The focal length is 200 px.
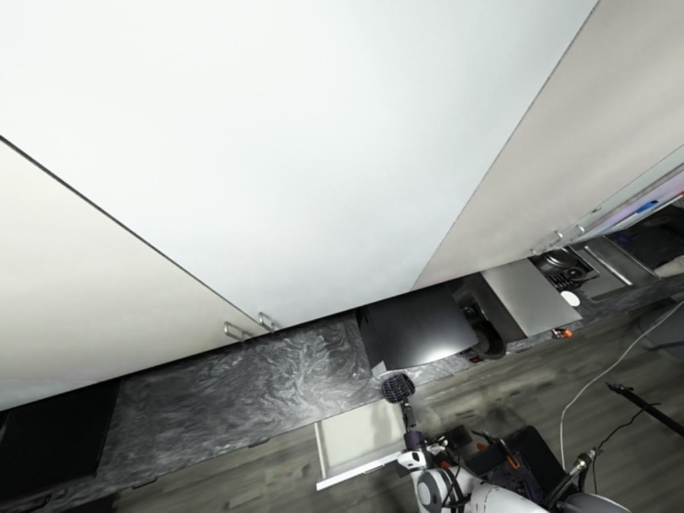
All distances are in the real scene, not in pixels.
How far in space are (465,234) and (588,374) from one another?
231.7cm

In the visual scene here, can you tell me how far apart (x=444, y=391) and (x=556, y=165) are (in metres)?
1.80

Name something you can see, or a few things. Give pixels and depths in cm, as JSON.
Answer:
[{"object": "wall cupboard door", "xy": [620, 58], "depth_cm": 22.2}]

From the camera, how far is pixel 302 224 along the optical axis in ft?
0.96

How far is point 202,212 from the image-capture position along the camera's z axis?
0.23 metres

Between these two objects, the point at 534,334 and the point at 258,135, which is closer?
the point at 258,135

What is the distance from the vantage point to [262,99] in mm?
164

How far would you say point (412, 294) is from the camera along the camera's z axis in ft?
2.45

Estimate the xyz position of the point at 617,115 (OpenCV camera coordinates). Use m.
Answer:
(0.399, -0.205, 0.292)

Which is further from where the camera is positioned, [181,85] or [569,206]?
[569,206]

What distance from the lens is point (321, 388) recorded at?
0.94 metres

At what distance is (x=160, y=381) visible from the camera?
96.6 centimetres

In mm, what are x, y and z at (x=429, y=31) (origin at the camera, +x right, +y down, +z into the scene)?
(69, -178, 159)

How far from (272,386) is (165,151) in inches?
41.57

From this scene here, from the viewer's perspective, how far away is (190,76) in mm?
143

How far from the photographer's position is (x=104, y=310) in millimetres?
324

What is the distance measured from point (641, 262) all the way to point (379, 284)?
6.315 feet

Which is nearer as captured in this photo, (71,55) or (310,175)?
(71,55)
